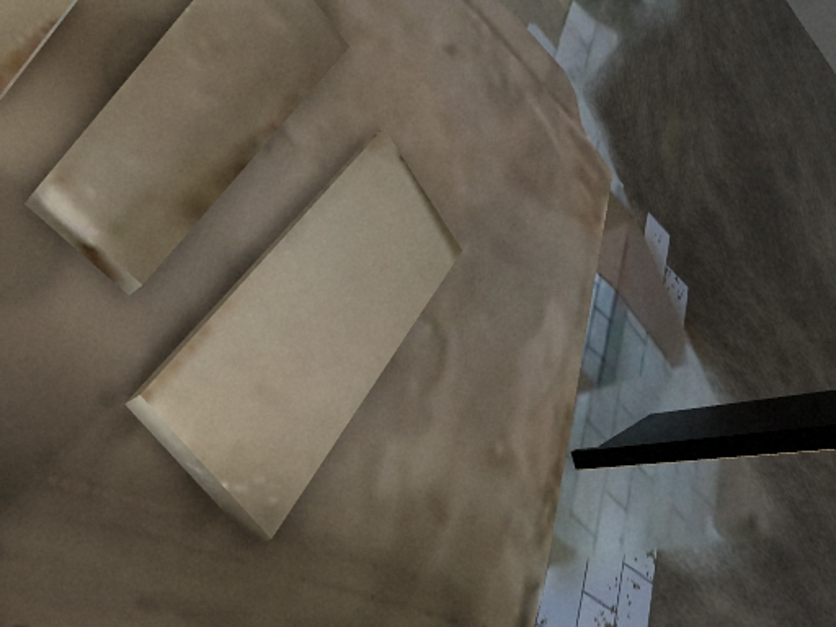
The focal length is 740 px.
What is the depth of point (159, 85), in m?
0.307
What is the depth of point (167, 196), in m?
0.297
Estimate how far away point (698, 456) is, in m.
1.527
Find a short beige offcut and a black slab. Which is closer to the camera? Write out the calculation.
Short beige offcut: at (244, 407), depth ≈ 29.4 cm
Black slab: at (673, 436), depth ≈ 170.3 cm
Compare the depths: 29.4 < 170.3
Closer to the camera: short beige offcut
